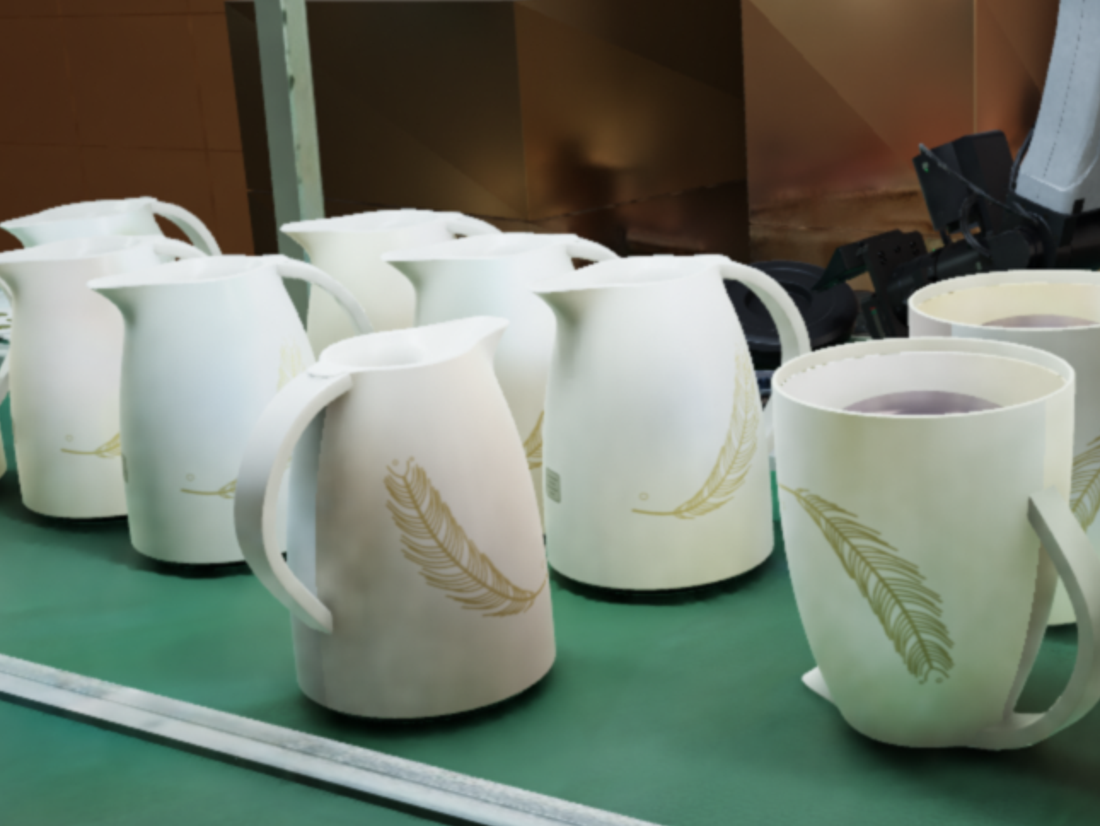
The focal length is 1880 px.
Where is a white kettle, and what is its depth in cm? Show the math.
Position in the image: (611, 487)
Edges: (661, 256), (690, 592)
Apparent size = √((690 − 661)² + (592 − 256)²) = 337 px
Actual size ≈ 22.1 cm
Depth = focal length × actual size / apparent size = 1880 × 22.1 / 337 = 123.3 cm
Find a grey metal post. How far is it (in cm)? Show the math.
Position in the image: (277, 14)
Edges: (259, 44), (308, 39)
Apparent size = √((308 − 259)² + (44 − 39)²) = 49 px
Actual size ≈ 4.2 cm
Depth = focal length × actual size / apparent size = 1880 × 4.2 / 49 = 161.1 cm
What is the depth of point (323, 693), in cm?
104.1
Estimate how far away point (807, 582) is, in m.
0.953
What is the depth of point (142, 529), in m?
1.296
